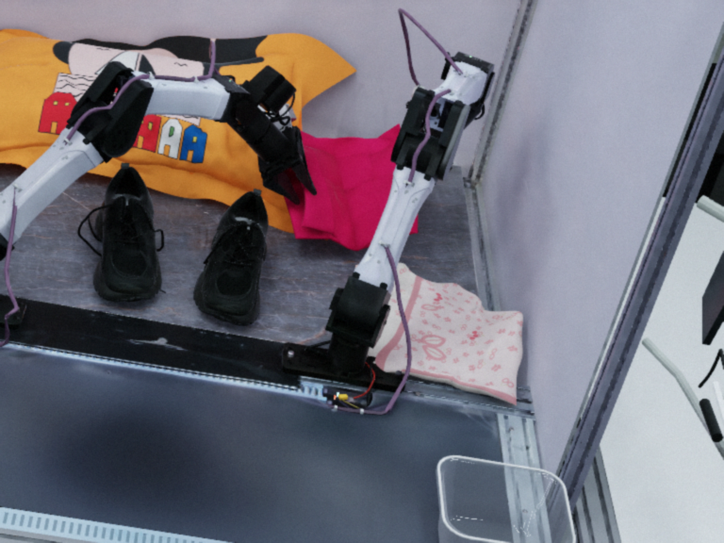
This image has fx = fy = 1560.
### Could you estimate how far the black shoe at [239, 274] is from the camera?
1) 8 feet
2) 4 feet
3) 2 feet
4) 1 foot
1)

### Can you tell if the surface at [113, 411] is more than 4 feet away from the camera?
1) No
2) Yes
2)

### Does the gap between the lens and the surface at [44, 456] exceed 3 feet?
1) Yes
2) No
1)

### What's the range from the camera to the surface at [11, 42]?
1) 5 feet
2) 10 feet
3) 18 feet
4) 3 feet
2)

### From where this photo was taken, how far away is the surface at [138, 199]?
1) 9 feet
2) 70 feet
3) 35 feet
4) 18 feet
1)

